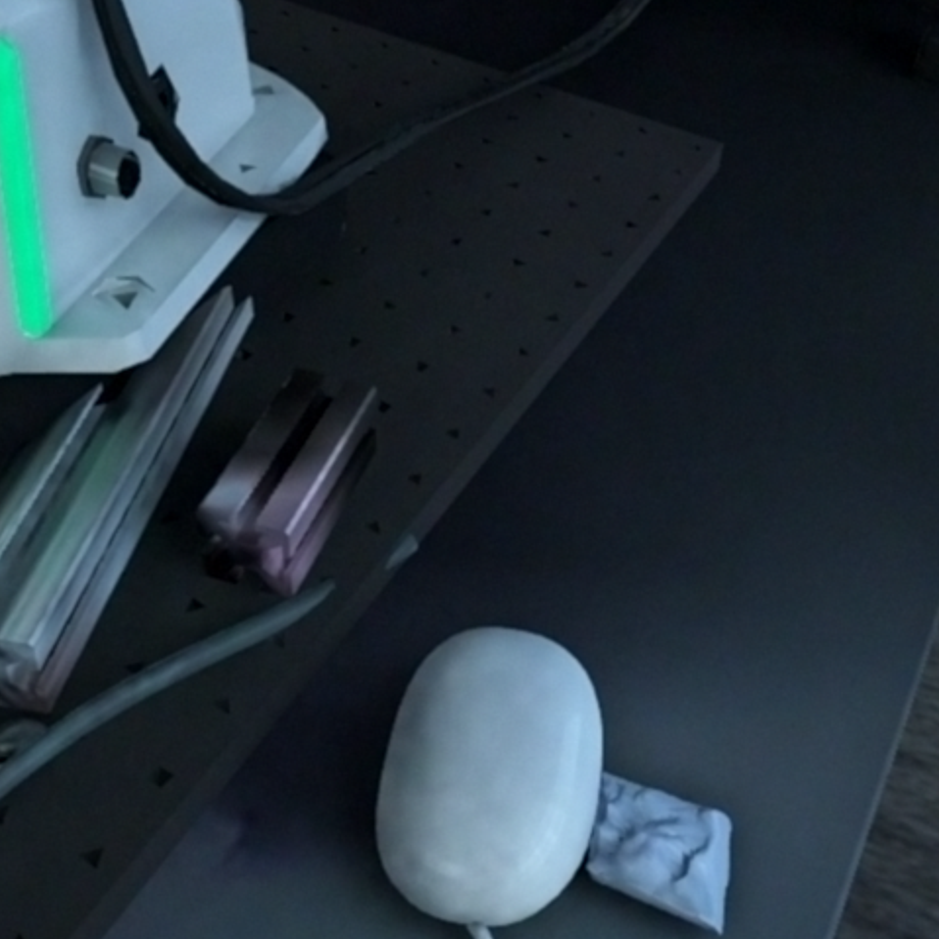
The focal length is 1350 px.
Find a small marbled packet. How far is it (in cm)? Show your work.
Pixel: (667, 843)
Edges: (594, 829), (729, 876)
Apparent span = √((729 − 594)² + (876 − 829)²) = 143 px
Physical span ≈ 3.6 cm
Depth = focal length × physical span ÷ apparent span = 1350 × 3.6 ÷ 143 = 34.0 cm
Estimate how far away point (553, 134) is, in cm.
57.4
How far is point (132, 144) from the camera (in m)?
0.386
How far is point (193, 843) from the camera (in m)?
0.327
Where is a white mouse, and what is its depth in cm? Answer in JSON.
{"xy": [481, 781], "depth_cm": 31.6}
